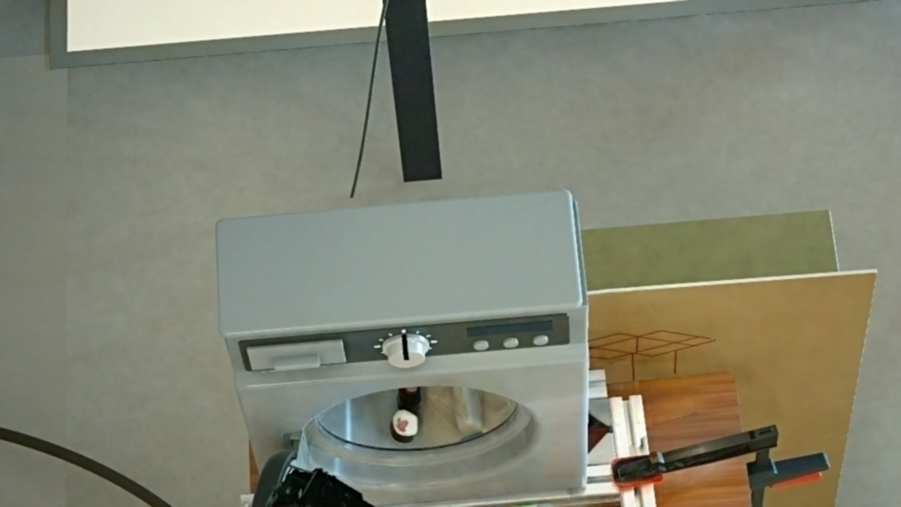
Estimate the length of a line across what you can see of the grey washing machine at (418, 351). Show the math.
Real size: about 38.4 cm
Endpoints: (232, 367), (587, 337)
Size in the image = sqrt((587 - 232)^2 + (367 - 337)^2) = 356 px
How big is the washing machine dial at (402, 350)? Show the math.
Real size: about 4.8 cm
Endpoints: (382, 350), (427, 350)
Size in the image = 427 - 382 = 45 px
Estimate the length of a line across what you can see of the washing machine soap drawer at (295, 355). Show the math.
Real size: about 10.2 cm
Endpoints: (249, 359), (344, 351)
Size in the image = sqrt((344 - 249)^2 + (359 - 351)^2) = 95 px
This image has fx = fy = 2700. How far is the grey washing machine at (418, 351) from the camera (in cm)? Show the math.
Depth = focal length * real size / size in the image = 2700 * 38.4 / 356 = 291.2 cm
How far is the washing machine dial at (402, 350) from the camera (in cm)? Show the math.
Depth = focal length * real size / size in the image = 2700 * 4.8 / 45 = 288.0 cm
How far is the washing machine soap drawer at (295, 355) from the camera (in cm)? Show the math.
Depth = focal length * real size / size in the image = 2700 * 10.2 / 95 = 289.9 cm
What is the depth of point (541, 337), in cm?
288.0
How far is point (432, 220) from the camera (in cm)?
288.4
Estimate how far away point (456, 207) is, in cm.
289.1
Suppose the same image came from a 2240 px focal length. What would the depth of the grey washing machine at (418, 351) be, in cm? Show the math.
Depth = focal length * real size / size in the image = 2240 * 38.4 / 356 = 241.6 cm
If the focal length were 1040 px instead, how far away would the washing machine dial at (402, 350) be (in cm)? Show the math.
Depth = focal length * real size / size in the image = 1040 * 4.8 / 45 = 110.9 cm
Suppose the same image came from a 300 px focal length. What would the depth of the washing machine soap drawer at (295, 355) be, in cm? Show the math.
Depth = focal length * real size / size in the image = 300 * 10.2 / 95 = 32.2 cm
